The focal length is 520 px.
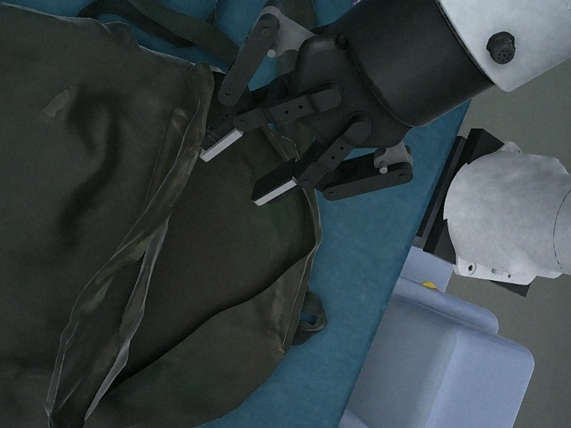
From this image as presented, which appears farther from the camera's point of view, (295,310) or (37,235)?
(295,310)

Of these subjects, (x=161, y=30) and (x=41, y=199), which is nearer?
(x=41, y=199)

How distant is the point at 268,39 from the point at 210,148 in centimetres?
8.8

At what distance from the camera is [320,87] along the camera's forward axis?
0.932 feet

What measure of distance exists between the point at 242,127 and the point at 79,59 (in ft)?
0.59

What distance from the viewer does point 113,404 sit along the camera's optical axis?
1.551ft

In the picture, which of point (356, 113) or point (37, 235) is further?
point (37, 235)

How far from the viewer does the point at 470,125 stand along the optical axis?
5.727ft

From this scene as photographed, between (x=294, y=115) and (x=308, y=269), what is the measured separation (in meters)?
0.29

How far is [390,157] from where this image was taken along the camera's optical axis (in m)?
0.32

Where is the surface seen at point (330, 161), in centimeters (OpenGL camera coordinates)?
(2.7, 3.2, -31.7)

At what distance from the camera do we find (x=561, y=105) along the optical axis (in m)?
1.95

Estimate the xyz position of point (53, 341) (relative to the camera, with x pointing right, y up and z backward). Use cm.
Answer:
(-19.4, -10.6, -43.8)

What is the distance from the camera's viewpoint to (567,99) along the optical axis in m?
1.96

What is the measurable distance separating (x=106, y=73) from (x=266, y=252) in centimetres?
24.0

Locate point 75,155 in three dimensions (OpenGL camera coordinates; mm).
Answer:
(-165, 46, -413)

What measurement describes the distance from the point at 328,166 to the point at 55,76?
0.23 m

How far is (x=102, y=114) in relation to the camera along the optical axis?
0.43 metres

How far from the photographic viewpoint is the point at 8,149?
1.314ft

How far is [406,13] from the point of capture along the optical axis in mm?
240

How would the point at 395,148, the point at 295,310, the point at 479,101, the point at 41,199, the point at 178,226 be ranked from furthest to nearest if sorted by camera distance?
1. the point at 479,101
2. the point at 295,310
3. the point at 178,226
4. the point at 41,199
5. the point at 395,148

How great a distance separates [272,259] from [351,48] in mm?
330

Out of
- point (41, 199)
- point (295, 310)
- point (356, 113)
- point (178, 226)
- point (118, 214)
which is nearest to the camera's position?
point (356, 113)
